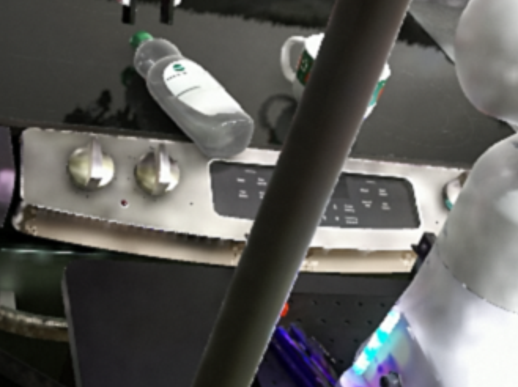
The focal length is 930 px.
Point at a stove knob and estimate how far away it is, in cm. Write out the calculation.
Pixel: (96, 175)
Opposite edges: (77, 149), (104, 187)
Apparent size = √((104 − 77)² + (187 − 149)²) = 47 px
Actual size ≈ 5.2 cm
Depth = focal length × actual size / apparent size = 930 × 5.2 / 47 = 102.9 cm
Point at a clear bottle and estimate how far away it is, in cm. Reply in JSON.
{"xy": [175, 79], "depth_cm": 113.0}
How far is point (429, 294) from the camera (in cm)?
72.6
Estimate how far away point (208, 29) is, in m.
1.402
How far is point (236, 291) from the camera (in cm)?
54.0
